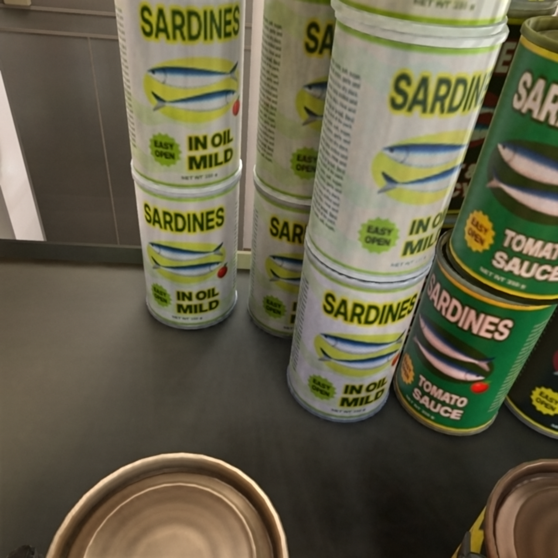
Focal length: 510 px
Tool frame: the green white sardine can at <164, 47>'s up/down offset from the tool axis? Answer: 8 cm up
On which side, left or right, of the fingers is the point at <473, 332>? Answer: Right
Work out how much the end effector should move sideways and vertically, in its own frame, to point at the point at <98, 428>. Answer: 8 cm to the left, 8 cm down
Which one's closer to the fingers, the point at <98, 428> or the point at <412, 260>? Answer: The point at <412, 260>
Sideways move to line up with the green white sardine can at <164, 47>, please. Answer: 4 cm to the left
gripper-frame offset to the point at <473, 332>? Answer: 8 cm to the right, 2 cm down, 12 cm forward
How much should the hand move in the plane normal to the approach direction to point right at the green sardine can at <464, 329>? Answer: 8 cm to the right, 2 cm down
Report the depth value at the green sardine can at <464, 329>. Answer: ~21 cm
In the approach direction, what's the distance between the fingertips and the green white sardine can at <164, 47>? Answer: ~15 cm
